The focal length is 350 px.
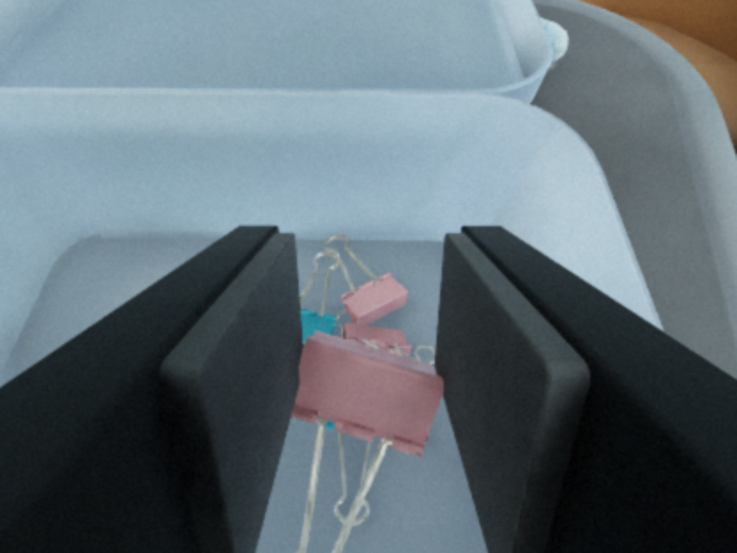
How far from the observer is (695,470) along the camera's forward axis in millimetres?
18

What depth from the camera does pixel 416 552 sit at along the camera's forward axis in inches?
4.93

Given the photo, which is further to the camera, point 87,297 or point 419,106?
point 87,297

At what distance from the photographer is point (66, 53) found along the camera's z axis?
5.81 inches

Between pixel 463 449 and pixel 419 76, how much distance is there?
0.138 metres

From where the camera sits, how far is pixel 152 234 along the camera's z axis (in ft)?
0.583

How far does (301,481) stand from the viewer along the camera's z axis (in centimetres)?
13.4

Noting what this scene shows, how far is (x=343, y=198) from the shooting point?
0.496 ft

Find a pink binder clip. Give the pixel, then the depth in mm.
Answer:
(327,393), 64 mm

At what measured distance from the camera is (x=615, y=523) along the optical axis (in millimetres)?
23

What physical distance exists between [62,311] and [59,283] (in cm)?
1.6

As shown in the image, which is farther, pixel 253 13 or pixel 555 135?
pixel 253 13

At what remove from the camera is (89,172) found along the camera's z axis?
0.138 meters

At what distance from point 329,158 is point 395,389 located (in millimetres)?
95

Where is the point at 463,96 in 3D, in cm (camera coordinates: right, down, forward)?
(2.9, -5.6, 10.6)

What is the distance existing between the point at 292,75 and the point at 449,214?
8.9 centimetres

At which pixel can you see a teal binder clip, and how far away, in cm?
(315, 322), 15.1 cm

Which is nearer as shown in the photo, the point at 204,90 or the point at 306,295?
the point at 204,90

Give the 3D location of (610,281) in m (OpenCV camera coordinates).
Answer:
(0.060, 0.001, 0.088)
